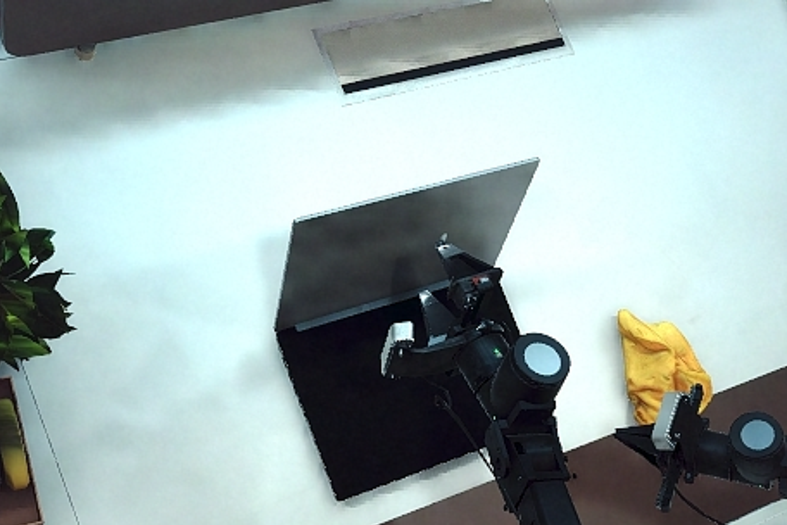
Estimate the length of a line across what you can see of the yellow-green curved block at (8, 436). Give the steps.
Real size ≈ 9.8 cm
Endpoints: (0, 399), (20, 488)
Size in pixels = √((20 - 0)² + (488 - 399)²) = 91 px
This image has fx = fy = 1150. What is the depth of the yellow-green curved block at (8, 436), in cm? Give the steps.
Distance = focal length × real size / size in pixels = 1150 × 9.8 / 91 = 123.8 cm
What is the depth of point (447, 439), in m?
1.48
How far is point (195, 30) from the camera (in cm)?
153.0
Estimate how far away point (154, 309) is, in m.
1.41
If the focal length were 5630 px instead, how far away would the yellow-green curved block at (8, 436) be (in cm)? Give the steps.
Distance = focal length × real size / size in pixels = 5630 × 9.8 / 91 = 606.3 cm
